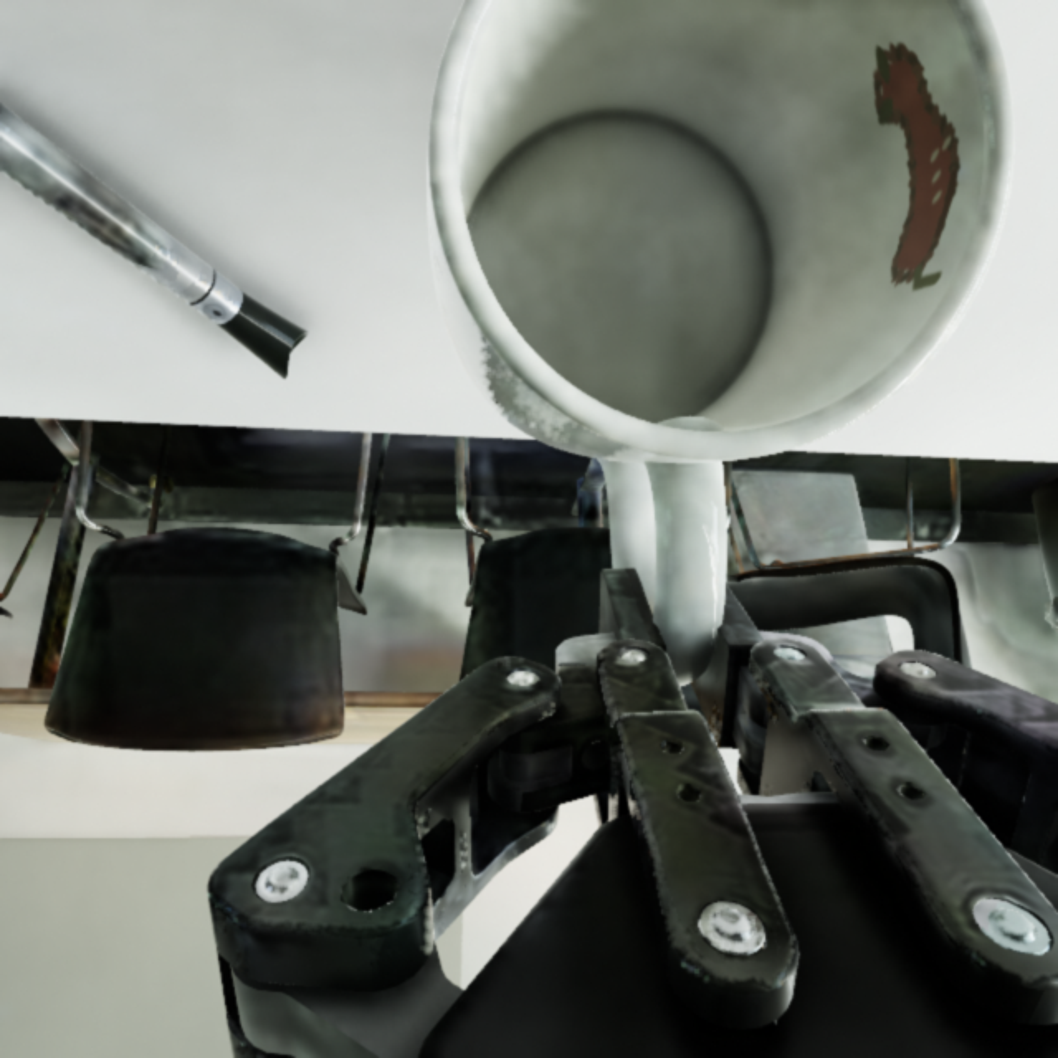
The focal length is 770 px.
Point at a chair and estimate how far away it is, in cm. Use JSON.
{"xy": [156, 625], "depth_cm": 125.8}
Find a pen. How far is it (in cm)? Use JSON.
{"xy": [205, 295], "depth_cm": 26.6}
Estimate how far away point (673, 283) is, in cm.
20.9
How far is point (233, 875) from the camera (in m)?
0.081
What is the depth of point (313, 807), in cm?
9.1
